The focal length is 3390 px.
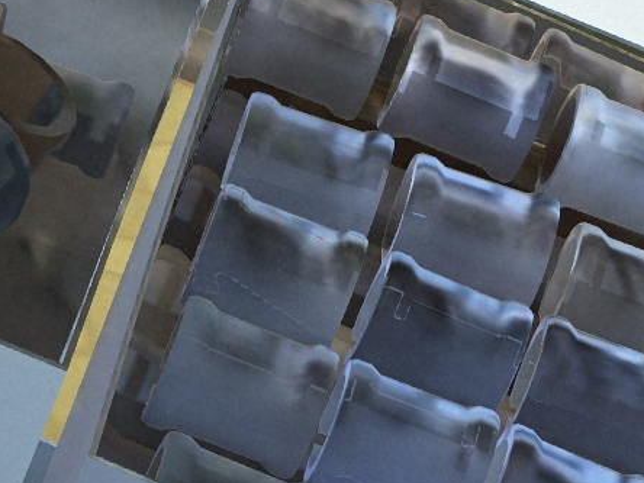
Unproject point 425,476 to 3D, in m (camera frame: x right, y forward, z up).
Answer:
(0.024, 0.791, -0.055)

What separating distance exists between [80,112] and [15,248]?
0.136 ft

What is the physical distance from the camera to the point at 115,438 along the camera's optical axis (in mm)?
792

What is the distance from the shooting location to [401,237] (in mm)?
851

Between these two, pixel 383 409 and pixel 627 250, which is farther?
pixel 627 250

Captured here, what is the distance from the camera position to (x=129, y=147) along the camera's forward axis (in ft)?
3.11

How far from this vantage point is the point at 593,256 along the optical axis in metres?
0.86

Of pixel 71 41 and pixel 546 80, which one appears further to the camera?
pixel 71 41

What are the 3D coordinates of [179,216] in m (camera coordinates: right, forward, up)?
(-0.036, 0.857, 0.006)

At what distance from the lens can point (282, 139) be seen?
84.9 cm

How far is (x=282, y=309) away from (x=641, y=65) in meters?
0.20

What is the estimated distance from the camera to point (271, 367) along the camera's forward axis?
78.9 centimetres

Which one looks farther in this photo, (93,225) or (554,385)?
(93,225)

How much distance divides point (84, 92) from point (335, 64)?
0.249ft

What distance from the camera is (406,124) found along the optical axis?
892mm

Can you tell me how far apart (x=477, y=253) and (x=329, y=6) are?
0.268 feet

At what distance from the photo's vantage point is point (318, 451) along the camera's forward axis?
2.662 feet
